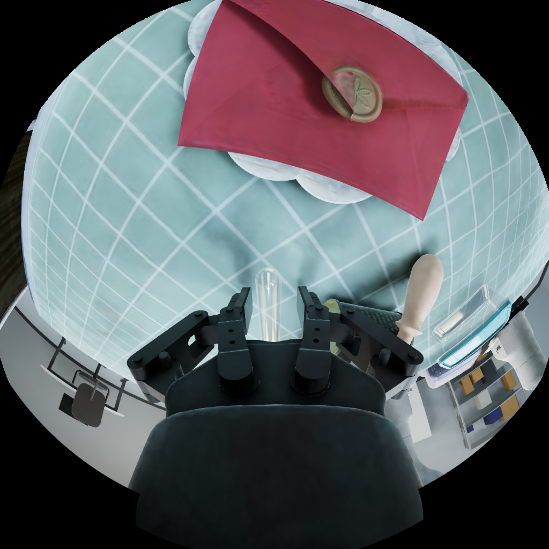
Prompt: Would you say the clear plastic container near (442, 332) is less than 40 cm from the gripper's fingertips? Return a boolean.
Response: True

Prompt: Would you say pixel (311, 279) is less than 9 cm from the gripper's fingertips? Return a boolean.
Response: True

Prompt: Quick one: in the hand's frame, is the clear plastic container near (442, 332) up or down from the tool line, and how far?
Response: Down by 7.5 cm

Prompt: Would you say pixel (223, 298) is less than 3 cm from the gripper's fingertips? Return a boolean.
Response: False

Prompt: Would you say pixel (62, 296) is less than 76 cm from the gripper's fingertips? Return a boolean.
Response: True

